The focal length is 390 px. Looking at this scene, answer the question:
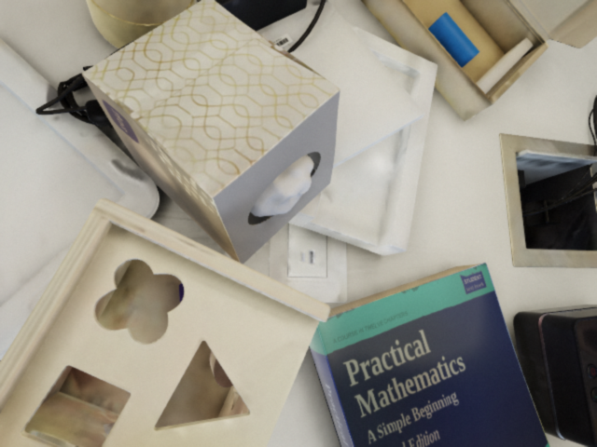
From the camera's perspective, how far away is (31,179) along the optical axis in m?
0.314

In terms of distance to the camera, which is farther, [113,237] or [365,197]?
[365,197]

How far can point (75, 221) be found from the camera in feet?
1.041

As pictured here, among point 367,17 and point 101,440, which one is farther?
point 367,17

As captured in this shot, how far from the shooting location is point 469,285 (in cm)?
36.7

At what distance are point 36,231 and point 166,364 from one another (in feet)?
0.605

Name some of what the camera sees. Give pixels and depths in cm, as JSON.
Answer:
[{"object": "patterned box", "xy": [183, 92], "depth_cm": 23.9}]

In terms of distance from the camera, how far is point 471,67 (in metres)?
0.472

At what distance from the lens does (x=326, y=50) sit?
37.7 cm

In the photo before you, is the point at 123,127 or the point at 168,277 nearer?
the point at 123,127

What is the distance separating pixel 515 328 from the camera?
421 millimetres

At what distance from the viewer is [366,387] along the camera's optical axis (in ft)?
1.060

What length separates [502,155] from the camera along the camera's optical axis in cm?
46.2

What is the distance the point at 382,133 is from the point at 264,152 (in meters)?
0.167

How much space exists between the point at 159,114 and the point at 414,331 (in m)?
0.271

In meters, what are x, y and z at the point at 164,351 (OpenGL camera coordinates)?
(-0.071, -0.068, -0.207)

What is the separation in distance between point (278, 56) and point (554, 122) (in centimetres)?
42.0

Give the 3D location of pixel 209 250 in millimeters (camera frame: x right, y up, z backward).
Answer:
(-48, -14, -212)
